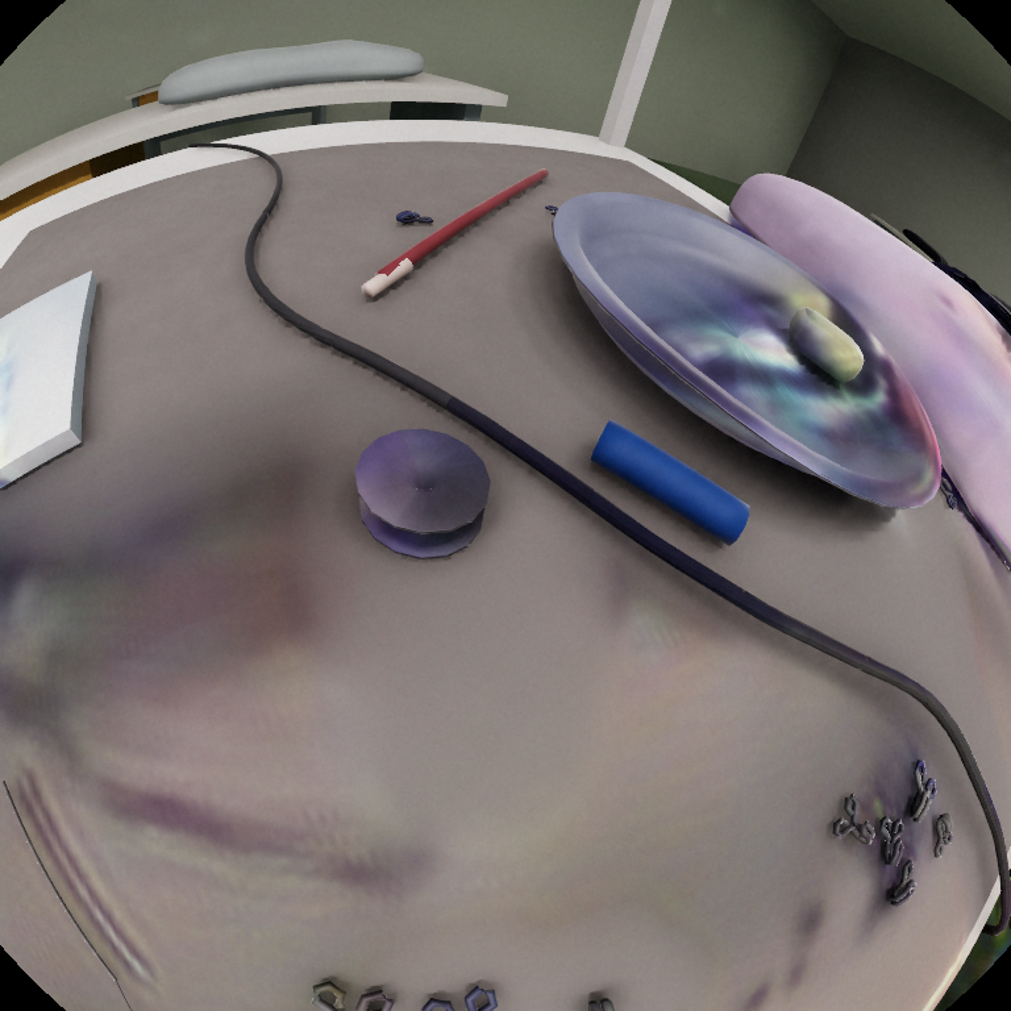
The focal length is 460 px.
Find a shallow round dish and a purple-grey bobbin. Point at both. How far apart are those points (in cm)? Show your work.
Shallow round dish: at (690, 292), depth ≈ 16.0 cm
Purple-grey bobbin: at (431, 487), depth ≈ 8.0 cm
Gap in the image plane ≈ 11.9 cm
Depth gap = 16.0 - 8.0 = 8.0 cm
Total distance = √(gap in the image plane² + depth gap²) = √(11.9² + 8.0²) = 14.3 cm
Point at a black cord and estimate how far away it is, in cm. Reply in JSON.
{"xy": [776, 620], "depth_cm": 7.8}
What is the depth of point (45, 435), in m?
0.070
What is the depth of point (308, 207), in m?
0.160
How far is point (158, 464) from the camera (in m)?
0.080
